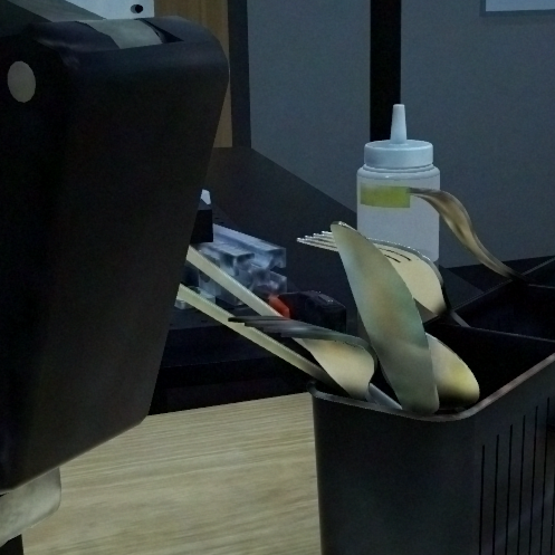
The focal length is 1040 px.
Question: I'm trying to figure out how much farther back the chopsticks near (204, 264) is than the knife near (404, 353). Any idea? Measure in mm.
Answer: roughly 43 millimetres

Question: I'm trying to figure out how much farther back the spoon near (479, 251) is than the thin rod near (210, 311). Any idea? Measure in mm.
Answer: roughly 116 millimetres

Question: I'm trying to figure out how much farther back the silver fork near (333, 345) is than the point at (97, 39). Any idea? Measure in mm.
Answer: roughly 209 millimetres

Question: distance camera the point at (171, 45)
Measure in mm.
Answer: roughly 118 millimetres

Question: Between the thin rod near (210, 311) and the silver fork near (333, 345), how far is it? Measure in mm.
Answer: roughly 42 millimetres

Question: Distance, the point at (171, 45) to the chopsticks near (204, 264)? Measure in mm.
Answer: roughly 209 millimetres

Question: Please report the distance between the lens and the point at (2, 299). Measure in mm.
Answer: roughly 120 millimetres

